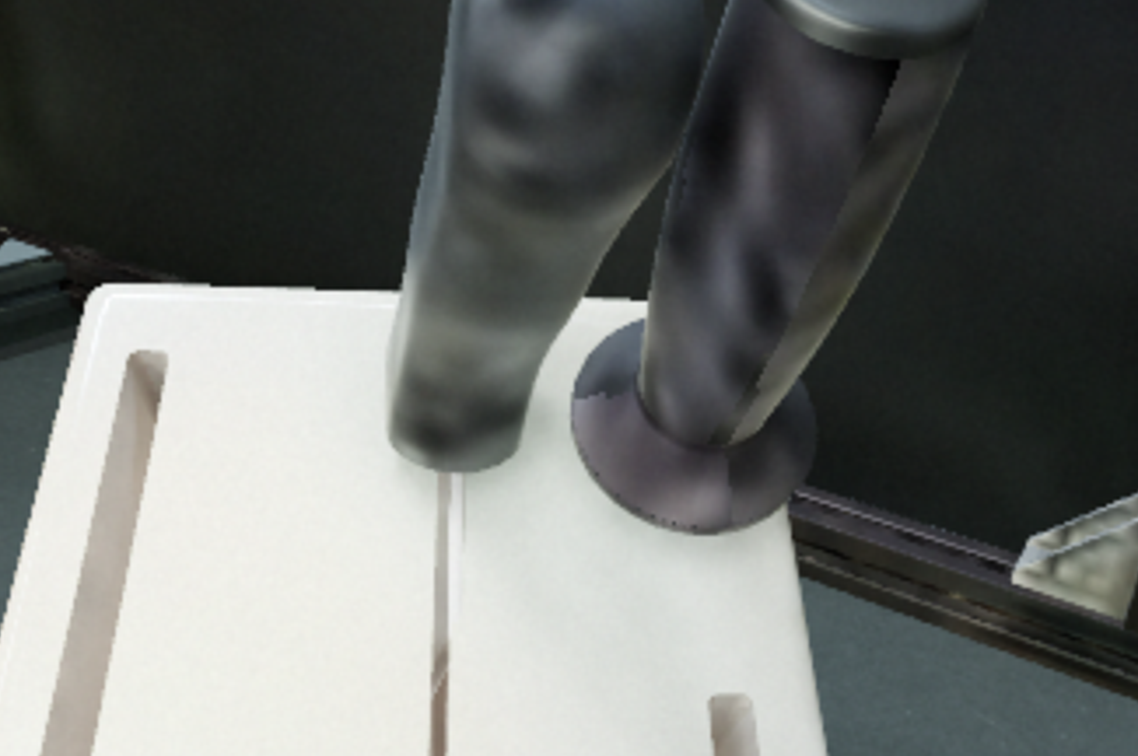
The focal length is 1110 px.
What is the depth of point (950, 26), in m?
0.062
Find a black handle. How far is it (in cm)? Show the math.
Position in the image: (782, 218)
Edge pixels: (676, 172), (875, 252)
Size in the image = sqrt((875 - 676)**2 + (252 - 172)**2) = 214 px
True size ~ 1.5 cm
Distance from the camera = focal length * true size / size in the image = 1110 * 1.5 / 214 = 7.8 cm
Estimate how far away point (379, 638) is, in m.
0.094
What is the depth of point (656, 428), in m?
0.101
